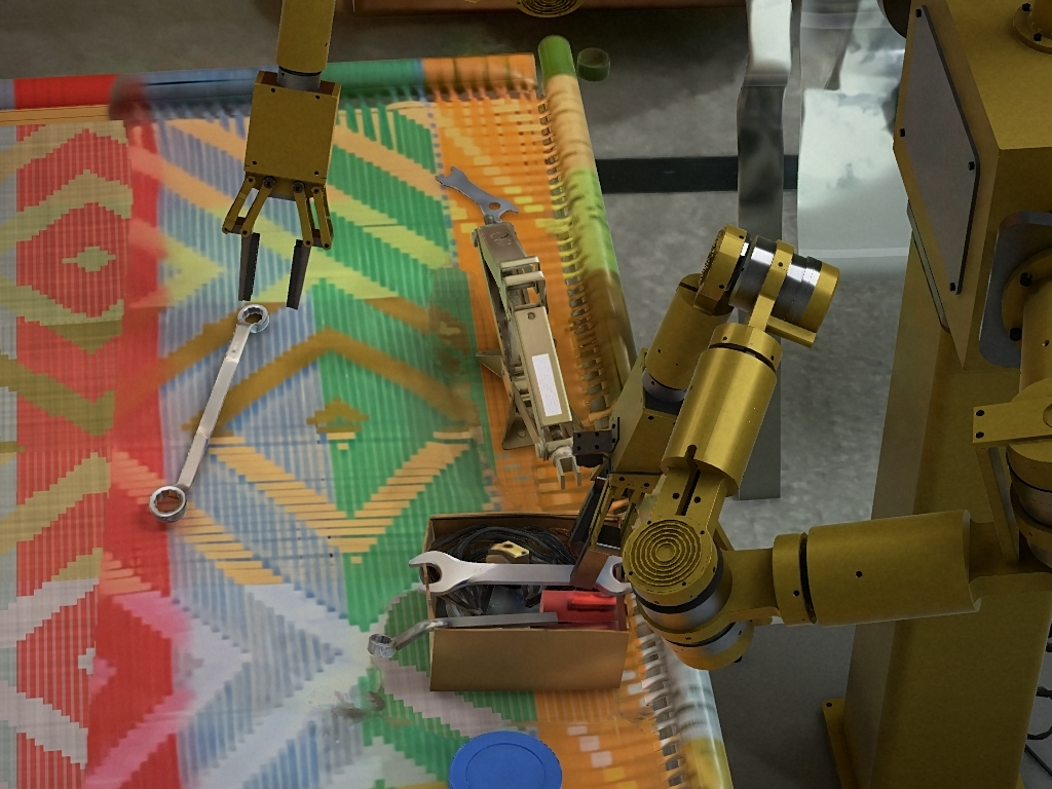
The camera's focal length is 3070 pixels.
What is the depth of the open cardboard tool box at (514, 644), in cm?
277.7
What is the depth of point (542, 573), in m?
2.814
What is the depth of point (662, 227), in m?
3.982
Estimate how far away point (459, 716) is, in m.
2.808
